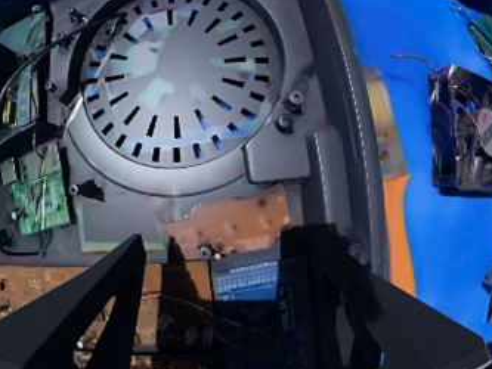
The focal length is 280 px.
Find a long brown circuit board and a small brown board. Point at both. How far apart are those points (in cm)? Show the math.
Long brown circuit board: at (170, 315), depth ≈ 13.6 cm
Small brown board: at (253, 219), depth ≈ 13.8 cm
Gap across the image ≈ 6.8 cm
Depth gap = 13.8 - 13.6 = 0.2 cm
Straight-line distance = √(gap across the image² + depth gap²) = √(6.8² + 0.2²) = 6.8 cm
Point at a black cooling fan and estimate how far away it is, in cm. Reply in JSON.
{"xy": [489, 143], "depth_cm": 12.4}
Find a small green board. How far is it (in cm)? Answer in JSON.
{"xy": [27, 179], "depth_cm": 13.7}
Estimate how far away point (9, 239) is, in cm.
14.2
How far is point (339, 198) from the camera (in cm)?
12.1
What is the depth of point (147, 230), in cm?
14.1
